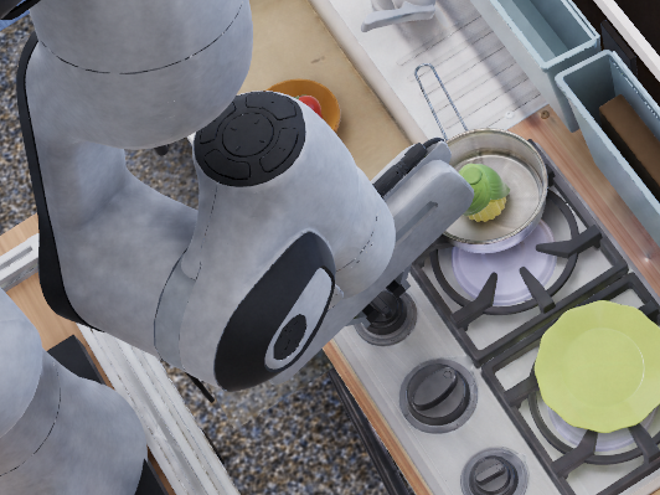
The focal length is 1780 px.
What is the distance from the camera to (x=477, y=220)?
135.0 centimetres

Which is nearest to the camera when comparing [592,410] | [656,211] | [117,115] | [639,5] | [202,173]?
[117,115]

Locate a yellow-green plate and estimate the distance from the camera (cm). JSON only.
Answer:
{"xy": [603, 388], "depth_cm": 127.5}

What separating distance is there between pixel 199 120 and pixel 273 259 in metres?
0.169

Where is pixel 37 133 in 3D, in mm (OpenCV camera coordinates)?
(-166, -65, 1029)

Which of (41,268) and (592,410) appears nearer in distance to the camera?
(41,268)

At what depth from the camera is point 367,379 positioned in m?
1.344

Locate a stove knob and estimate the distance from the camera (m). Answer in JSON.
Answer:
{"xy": [447, 386], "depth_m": 1.302}

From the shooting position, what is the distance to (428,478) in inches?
51.27

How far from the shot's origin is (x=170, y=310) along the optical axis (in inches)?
42.79

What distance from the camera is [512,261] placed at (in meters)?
1.348

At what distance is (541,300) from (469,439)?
116mm

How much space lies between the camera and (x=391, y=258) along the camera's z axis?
125.9cm

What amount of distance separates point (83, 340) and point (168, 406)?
4.03 inches

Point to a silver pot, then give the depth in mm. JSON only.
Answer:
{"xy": [501, 149], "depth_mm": 1373}

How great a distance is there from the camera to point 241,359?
3.549 ft

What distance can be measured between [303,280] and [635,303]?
339 mm

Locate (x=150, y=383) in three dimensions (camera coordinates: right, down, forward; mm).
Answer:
(-137, 105, 1372)

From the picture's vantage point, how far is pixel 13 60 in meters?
2.211

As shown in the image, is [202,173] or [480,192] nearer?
[202,173]
